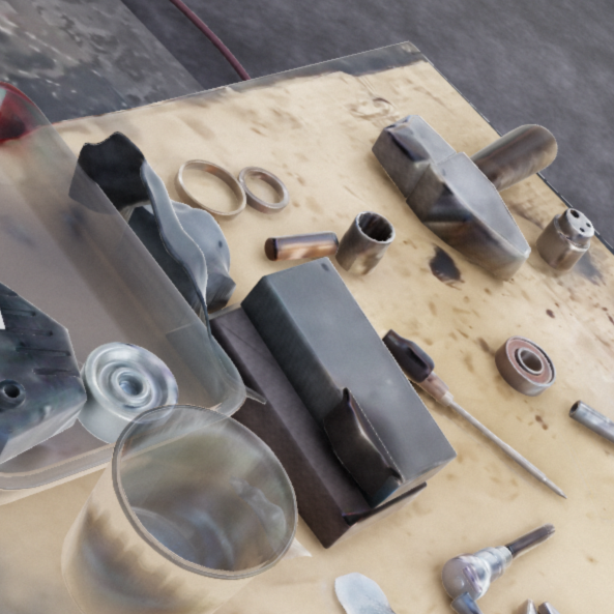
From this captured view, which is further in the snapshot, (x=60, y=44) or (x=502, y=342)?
(x=60, y=44)

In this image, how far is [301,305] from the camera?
62.5 cm

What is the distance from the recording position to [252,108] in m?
0.830

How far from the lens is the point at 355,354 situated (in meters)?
0.627

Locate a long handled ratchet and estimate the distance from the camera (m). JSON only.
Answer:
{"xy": [474, 575], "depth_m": 0.612}

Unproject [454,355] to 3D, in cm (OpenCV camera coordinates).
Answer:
(9.2, 3.0, 76.0)

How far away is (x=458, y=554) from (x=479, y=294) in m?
0.223

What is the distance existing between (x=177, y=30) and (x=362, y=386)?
5.440 ft

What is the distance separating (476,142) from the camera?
0.950 m

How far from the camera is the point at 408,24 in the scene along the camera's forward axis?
2.643 m

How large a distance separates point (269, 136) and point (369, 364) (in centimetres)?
24.4

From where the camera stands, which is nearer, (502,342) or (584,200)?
(502,342)

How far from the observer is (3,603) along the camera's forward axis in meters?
0.498

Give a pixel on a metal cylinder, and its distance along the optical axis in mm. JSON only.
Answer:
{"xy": [561, 230], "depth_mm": 873}

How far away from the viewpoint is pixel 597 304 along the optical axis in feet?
2.905

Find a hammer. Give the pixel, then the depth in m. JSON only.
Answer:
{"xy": [463, 192], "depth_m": 0.820}

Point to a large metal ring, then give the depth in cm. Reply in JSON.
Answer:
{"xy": [232, 185], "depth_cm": 75.3}

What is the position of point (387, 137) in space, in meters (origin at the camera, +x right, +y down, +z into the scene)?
(0.055, -0.116, 0.834)

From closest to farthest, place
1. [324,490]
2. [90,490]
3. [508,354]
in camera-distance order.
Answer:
1. [90,490]
2. [324,490]
3. [508,354]

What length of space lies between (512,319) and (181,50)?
1.435m

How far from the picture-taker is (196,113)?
79.4 centimetres
